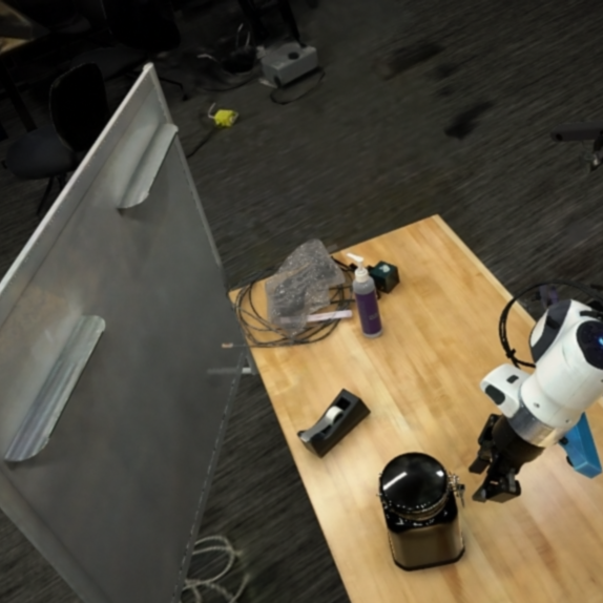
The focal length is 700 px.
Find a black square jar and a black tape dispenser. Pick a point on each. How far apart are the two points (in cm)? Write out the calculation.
Black square jar: pixel (428, 521), depth ~ 108.0 cm
Black tape dispenser: pixel (352, 409), depth ~ 137.6 cm
Difference across the image ~ 16.3 cm
Depth difference = 137.6 - 108.0 = 29.6 cm
Straight-line distance = sqrt(difference across the image**2 + depth difference**2) = sqrt(16.3**2 + 29.6**2) = 33.8 cm
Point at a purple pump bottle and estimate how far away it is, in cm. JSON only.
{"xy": [369, 317], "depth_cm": 153.5}
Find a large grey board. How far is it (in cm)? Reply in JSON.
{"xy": [71, 390], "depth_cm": 137.2}
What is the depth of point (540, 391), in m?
0.92
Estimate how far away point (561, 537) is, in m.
1.16
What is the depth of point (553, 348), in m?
0.92
